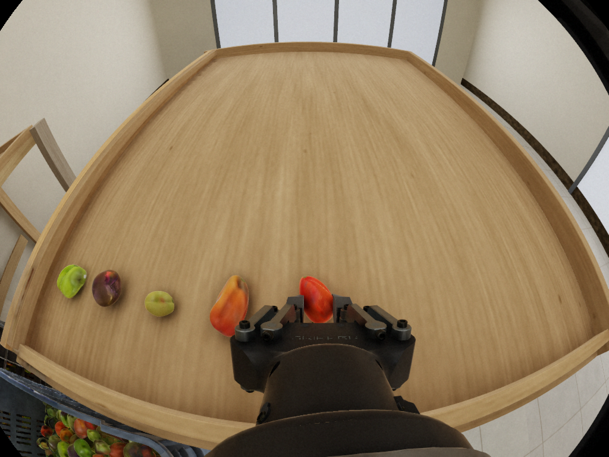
The lime green pepper at (75, 280) has a depth from the camera of 22.7 cm.
Of the two, the brownish-purple oval fruit at (105, 284) and the spot at pixel (489, 387), the one nearest the camera is the spot at pixel (489, 387).
The camera is separated from the spot at pixel (180, 263) by 26.9 cm.
The camera's distance to the orange pepper at (225, 306) comes out to 20.9 cm.
Relative to the camera, the spot at pixel (67, 213) sits at a depth of 27.3 cm.
Going straight from the orange pepper at (225, 306) to the spot at pixel (233, 196) covers 17.3 cm.
